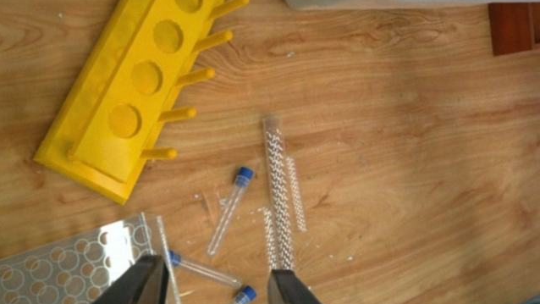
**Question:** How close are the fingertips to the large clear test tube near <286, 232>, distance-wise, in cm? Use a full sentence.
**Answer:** The distance from the fingertips to the large clear test tube near <286, 232> is 36.2 cm.

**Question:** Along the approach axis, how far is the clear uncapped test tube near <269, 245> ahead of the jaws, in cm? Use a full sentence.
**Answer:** Depth-wise, along the approach, the clear uncapped test tube near <269, 245> lies in front of the fingers by 21.3 cm.

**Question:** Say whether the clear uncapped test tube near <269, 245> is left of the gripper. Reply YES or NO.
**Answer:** NO

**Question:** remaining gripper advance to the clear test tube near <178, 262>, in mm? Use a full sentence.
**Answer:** The remaining forward travel before the fingers are even with the clear test tube near <178, 262> is 171 mm.

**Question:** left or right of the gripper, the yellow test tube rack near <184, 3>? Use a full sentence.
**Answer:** The side of the gripper that the yellow test tube rack near <184, 3> is on is the left.

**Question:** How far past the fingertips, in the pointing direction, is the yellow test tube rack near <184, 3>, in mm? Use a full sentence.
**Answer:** Along where the gripper points, the separation between its tips and the yellow test tube rack near <184, 3> is 323 mm.

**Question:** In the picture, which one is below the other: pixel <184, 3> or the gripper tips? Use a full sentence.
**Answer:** The gripper tips appear below pixel <184, 3> in the picture.

